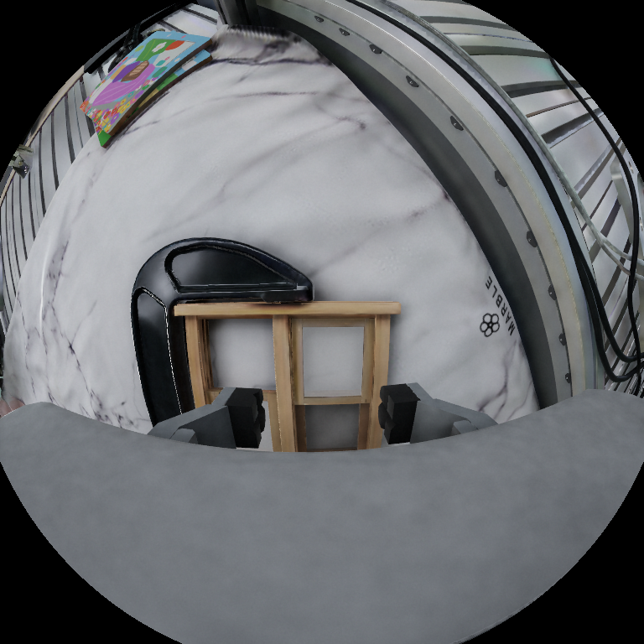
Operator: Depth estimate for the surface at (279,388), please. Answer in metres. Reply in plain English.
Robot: The depth is 0.150 m.
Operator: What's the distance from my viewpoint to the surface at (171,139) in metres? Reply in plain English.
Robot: It's about 0.133 m away.
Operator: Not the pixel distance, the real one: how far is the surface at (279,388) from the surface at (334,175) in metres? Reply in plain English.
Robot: Straight line: 0.146 m.
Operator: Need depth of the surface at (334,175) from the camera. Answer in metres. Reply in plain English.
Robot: Somewhere near 0.143 m.
